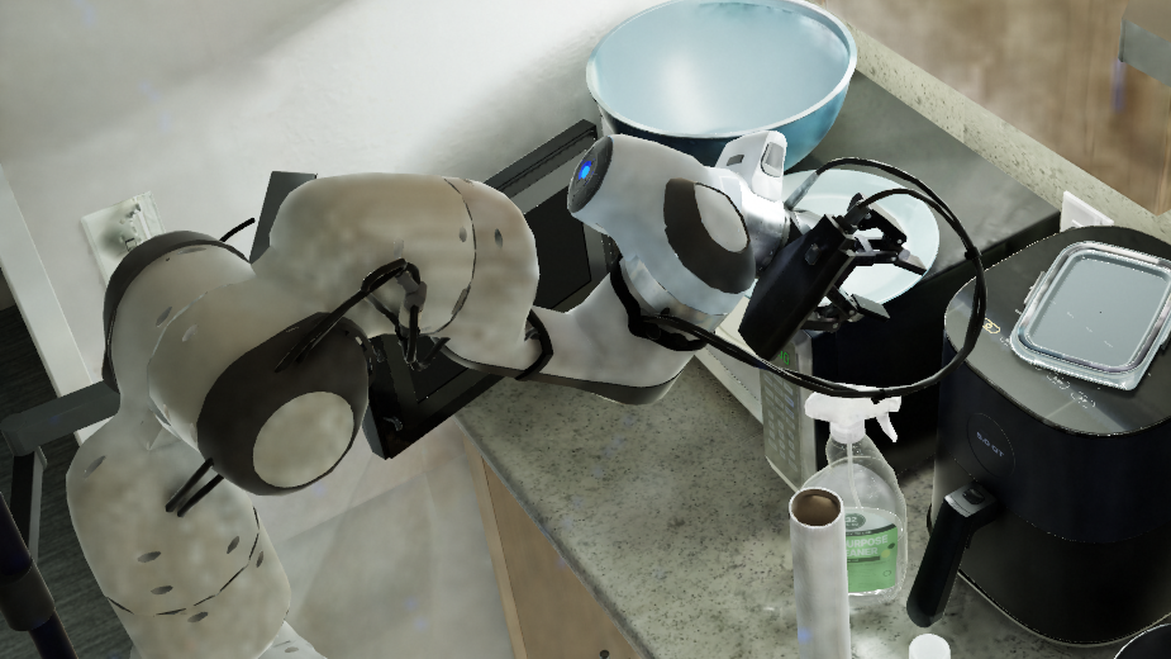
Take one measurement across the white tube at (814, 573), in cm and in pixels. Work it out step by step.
Real span ≈ 4.7 cm
Edges: (793, 574), (846, 572)
Span in the image = √((846 − 793)² + (574 − 572)²) = 53 px
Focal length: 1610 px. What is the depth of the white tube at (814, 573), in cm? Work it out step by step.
Distance from the camera = focal length × real span ÷ span in the image = 1610 × 4.7 ÷ 53 = 142.8 cm
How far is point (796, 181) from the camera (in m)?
1.737
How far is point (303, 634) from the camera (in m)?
2.173
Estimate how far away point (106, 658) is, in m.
2.806
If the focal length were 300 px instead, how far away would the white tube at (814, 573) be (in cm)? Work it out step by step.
Distance from the camera = focal length × real span ÷ span in the image = 300 × 4.7 ÷ 53 = 26.6 cm
